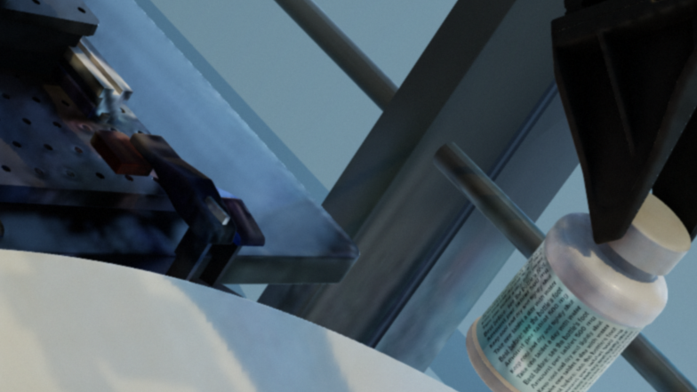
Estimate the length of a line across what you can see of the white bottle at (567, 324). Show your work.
Real size ≈ 5.3 cm
Edges: (512, 278), (611, 362)
Size in pixels = √((611 − 512)² + (362 − 278)²) = 130 px
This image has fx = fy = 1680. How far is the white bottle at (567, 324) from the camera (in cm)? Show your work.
Depth = focal length × real size ÷ size in pixels = 1680 × 5.3 ÷ 130 = 68.5 cm
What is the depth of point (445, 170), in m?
1.882
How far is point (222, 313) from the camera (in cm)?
95.1
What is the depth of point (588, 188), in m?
0.653
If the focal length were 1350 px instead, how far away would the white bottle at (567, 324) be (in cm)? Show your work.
Depth = focal length × real size ÷ size in pixels = 1350 × 5.3 ÷ 130 = 55.0 cm
